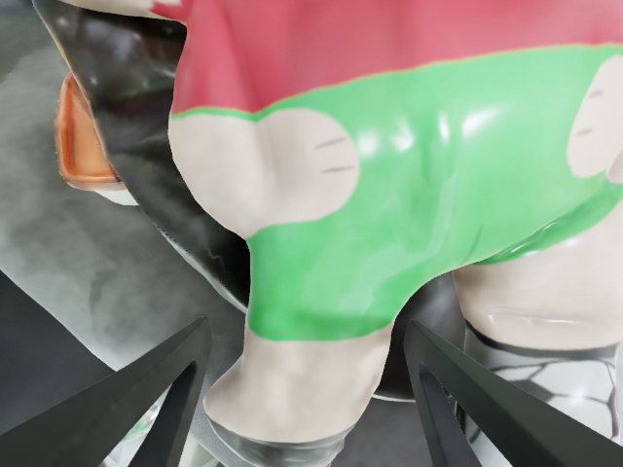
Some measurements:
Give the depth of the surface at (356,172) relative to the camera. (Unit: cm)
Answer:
~6.6 centimeters
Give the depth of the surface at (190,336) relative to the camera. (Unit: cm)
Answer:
~8.6 centimeters
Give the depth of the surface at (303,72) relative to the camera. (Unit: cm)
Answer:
~6.3 centimeters
